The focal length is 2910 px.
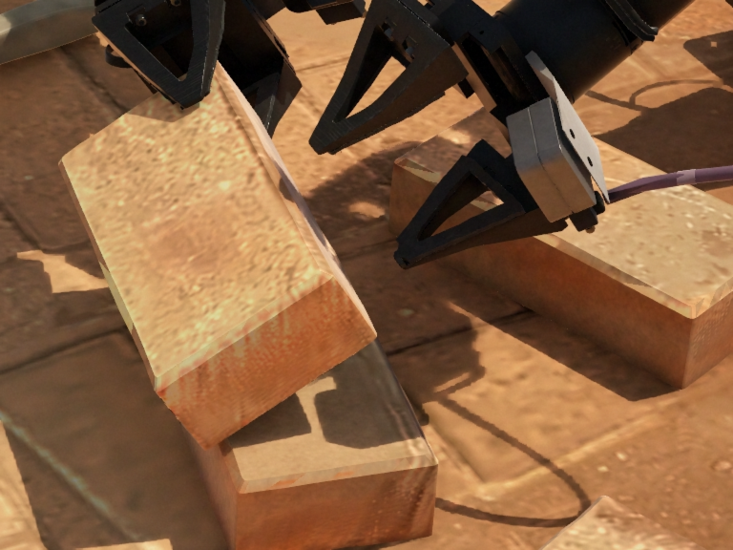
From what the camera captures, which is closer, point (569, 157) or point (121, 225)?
point (569, 157)

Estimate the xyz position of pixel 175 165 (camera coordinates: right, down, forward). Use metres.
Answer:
(-0.093, -0.053, 1.416)

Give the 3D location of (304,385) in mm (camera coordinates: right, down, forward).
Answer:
(-28, 51, 1344)

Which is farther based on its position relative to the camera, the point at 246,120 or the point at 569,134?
the point at 246,120

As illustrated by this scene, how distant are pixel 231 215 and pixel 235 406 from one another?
94mm

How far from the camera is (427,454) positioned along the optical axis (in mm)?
1351

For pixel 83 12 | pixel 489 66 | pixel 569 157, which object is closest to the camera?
pixel 569 157

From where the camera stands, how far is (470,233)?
4.594ft

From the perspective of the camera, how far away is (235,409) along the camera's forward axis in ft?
4.391

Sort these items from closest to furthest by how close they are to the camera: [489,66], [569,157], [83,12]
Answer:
[569,157], [489,66], [83,12]

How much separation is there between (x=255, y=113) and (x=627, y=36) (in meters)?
0.209

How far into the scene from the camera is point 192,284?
53.18 inches

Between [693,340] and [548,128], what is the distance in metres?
0.201

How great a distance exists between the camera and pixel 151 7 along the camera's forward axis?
1.469 m

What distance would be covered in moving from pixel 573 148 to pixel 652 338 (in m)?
0.183

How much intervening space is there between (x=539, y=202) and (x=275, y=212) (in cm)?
12.7

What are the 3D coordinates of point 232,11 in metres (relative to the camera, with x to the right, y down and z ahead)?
(-0.069, -0.136, 1.500)

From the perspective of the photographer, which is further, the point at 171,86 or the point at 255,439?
the point at 171,86

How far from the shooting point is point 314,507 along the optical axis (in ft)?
4.410

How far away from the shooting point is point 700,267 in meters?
1.485

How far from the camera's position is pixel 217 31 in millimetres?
1459

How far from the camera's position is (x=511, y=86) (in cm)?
136.0

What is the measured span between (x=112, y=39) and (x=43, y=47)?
24.1 centimetres
